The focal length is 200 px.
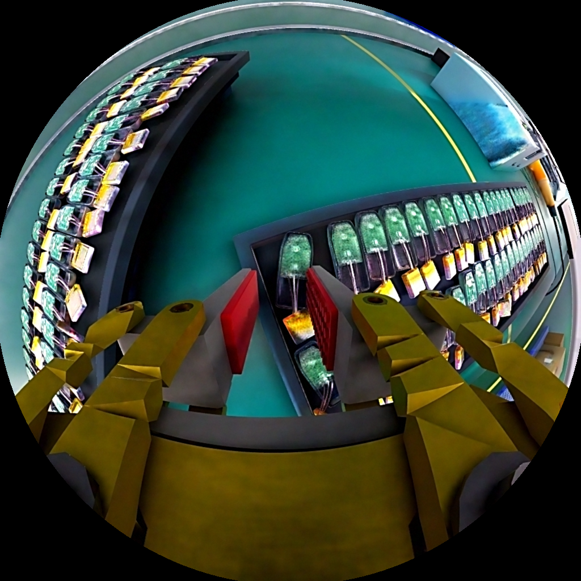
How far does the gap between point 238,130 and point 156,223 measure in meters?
0.11

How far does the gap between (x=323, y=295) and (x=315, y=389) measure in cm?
7.9

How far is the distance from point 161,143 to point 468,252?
0.23 metres

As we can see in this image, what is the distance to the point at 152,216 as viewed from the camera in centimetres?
12.4

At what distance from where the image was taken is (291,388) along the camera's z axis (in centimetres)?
11.8

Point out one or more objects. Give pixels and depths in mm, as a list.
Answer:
- board (475,216): 127 mm

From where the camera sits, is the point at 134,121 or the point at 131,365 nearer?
the point at 131,365

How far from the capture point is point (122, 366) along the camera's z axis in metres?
0.02

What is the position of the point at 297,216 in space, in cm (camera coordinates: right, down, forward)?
(0.4, -4.6, 12.1)

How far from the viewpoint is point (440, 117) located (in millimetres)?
151

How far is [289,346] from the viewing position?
130mm

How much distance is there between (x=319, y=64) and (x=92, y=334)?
336mm

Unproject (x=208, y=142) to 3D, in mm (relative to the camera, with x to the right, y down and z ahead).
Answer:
(-72, -131, 136)

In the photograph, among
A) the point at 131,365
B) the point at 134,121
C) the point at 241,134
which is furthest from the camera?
the point at 241,134

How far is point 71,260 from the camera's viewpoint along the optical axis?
71 millimetres

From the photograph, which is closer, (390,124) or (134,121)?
(134,121)

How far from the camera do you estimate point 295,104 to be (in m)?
0.14

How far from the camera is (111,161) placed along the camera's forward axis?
0.247ft
